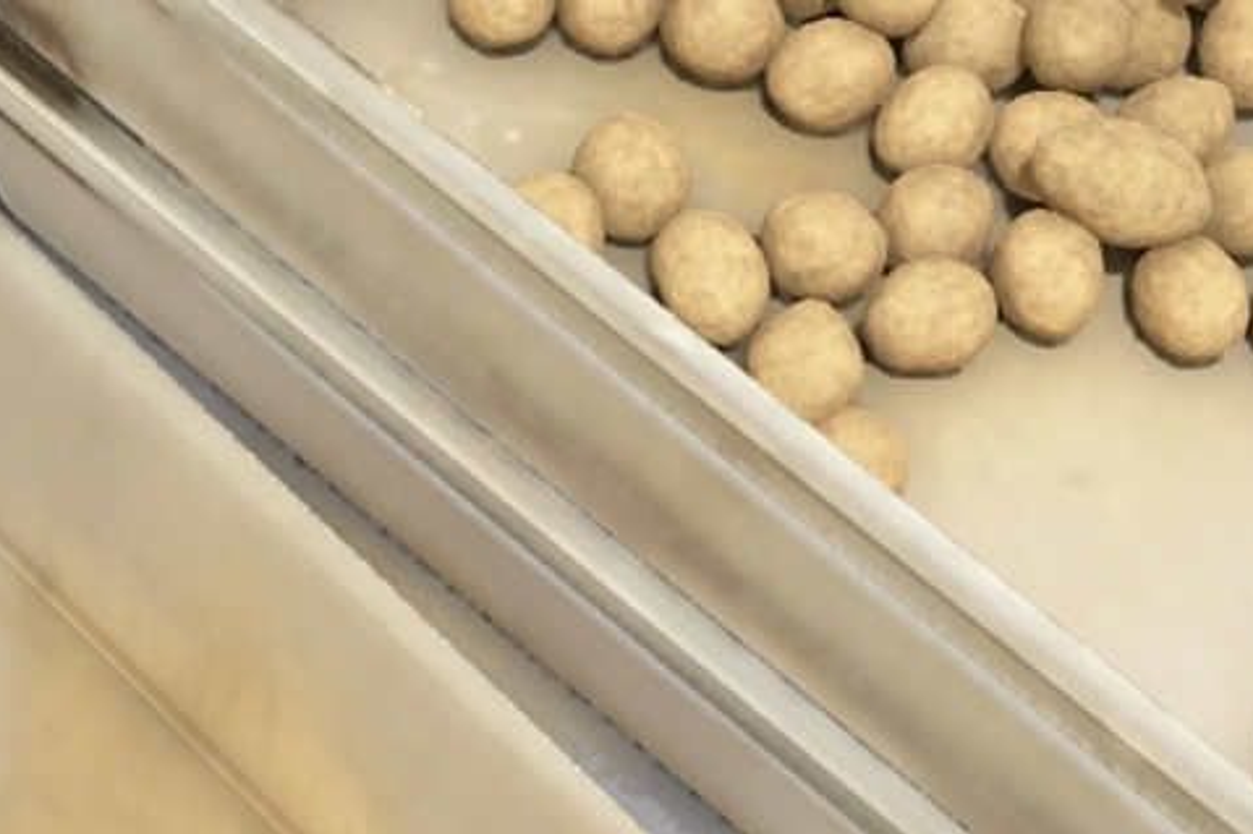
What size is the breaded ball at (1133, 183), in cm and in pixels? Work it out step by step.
True size ≈ 4.0 cm
Endpoints: (1033, 183), (1205, 183)
Size in the image = 1205 − 1033 = 172 px
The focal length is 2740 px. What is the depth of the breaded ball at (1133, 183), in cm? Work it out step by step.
Distance from the camera = focal length × true size / size in the image = 2740 × 4.0 / 172 = 63.7 cm
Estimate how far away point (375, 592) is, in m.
0.590
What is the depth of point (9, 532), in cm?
68.1
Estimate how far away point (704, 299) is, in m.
0.634
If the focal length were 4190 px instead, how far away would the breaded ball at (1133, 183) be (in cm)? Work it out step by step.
Distance from the camera = focal length × true size / size in the image = 4190 × 4.0 / 172 = 97.4 cm
